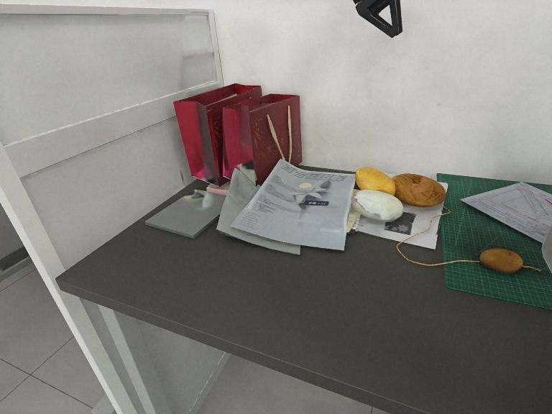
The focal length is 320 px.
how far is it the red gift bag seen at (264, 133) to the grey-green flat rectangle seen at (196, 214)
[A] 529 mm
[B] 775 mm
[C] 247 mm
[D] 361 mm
[C]
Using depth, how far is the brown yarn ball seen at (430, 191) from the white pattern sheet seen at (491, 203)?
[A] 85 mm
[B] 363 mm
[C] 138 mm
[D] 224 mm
[C]
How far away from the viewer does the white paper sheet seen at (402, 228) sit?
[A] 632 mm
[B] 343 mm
[A]
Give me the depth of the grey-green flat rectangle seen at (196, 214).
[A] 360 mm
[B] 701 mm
[B]
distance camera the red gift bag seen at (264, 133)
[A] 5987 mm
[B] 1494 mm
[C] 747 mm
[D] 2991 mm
[C]
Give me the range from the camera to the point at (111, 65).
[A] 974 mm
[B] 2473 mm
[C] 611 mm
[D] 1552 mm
[C]
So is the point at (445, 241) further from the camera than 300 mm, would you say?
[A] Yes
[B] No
[A]
